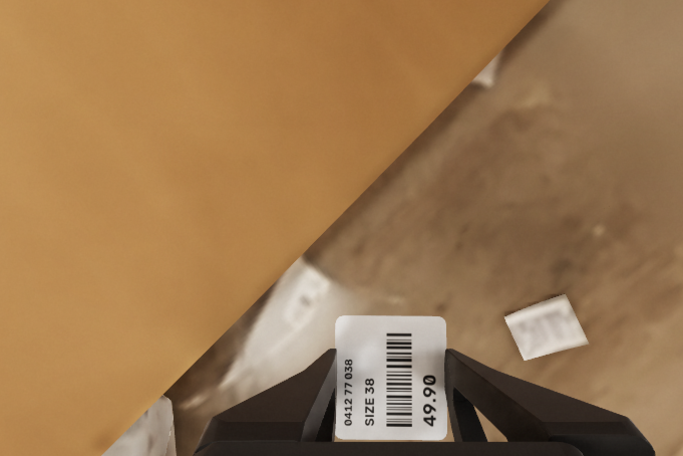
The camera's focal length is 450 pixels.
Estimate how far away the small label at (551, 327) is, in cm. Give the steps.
Real span ≈ 4.0 cm
Edges: (515, 342), (576, 318)
Span in pixels = √((576 − 515)² + (342 − 318)²) = 66 px
Distance = focal length × real span ÷ span in pixels = 450 × 4.0 ÷ 66 = 27.3 cm
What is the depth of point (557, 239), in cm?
27.9
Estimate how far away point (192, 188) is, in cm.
14.8
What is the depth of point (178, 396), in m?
0.277
